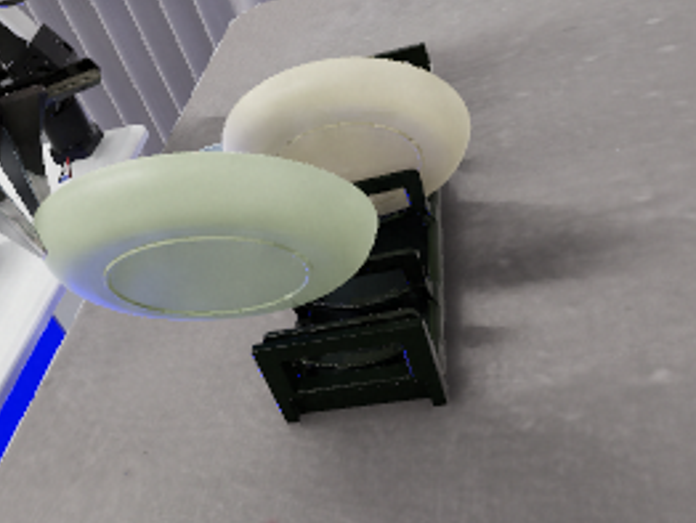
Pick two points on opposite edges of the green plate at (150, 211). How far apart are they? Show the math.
Actual span ≈ 17.5 cm
Opposite edges: (40, 236), (374, 236)
Span in the image = 374 - 40 = 334 px
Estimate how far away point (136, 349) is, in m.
0.67
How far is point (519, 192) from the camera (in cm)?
65.0
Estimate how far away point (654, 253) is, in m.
0.55
